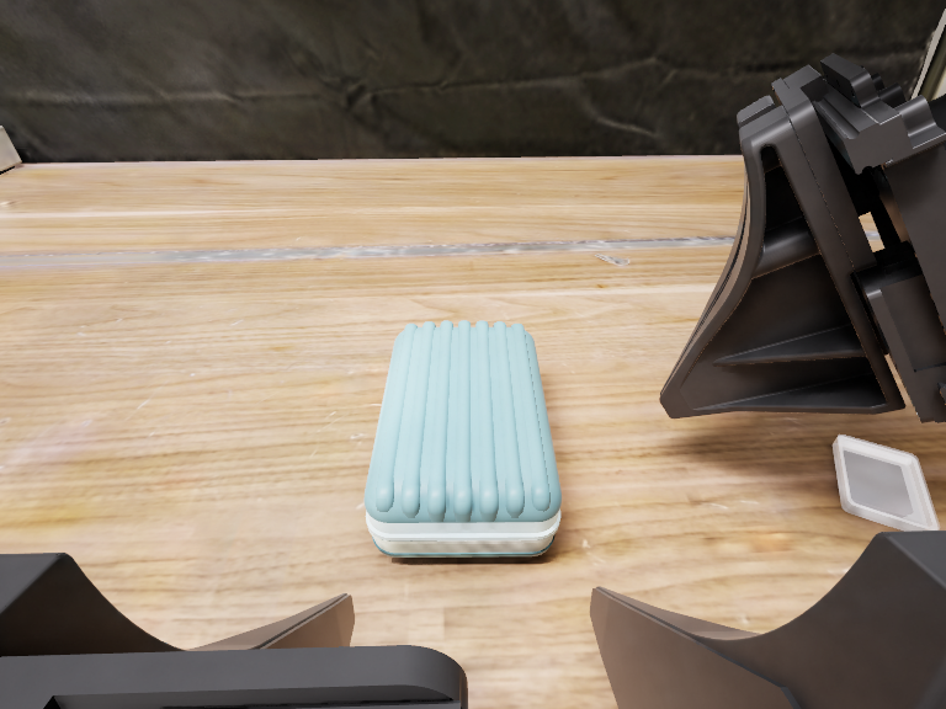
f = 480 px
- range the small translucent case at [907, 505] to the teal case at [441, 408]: 8.3 in
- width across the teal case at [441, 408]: 2.8 in
